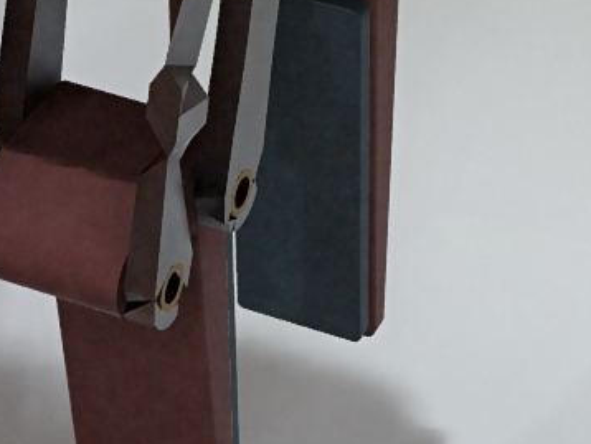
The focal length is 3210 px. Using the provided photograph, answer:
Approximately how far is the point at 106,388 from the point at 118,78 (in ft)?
0.66

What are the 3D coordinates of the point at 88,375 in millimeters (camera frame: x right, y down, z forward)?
(-27, 20, 411)

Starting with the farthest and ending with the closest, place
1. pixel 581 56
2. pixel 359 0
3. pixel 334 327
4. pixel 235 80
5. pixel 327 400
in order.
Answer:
pixel 581 56 > pixel 327 400 > pixel 334 327 > pixel 359 0 > pixel 235 80

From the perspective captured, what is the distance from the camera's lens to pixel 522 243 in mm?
569

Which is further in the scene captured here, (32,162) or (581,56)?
(581,56)

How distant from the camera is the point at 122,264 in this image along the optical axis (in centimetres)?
36.3

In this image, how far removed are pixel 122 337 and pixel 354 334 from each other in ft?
0.20

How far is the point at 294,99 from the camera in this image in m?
0.43

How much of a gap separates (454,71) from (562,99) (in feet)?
0.07

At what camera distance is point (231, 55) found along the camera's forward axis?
0.37 m

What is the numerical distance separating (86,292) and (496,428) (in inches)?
7.06

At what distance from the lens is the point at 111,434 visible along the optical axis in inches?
16.43

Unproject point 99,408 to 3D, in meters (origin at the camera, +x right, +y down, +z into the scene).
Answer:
(-0.025, 0.024, 0.415)

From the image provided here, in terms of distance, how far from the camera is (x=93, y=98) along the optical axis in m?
0.39

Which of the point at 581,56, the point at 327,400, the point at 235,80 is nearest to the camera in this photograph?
the point at 235,80

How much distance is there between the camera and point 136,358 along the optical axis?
40.4cm

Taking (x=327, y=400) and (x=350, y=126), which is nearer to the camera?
(x=350, y=126)

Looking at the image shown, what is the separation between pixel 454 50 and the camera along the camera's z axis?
2.005 feet

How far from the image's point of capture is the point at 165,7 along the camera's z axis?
623 millimetres

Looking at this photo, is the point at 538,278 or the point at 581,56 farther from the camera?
the point at 581,56

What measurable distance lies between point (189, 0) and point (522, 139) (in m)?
0.25

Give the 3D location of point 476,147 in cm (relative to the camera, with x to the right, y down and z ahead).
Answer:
(3.3, -1.4, 58.9)

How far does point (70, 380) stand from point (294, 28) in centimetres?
5.6
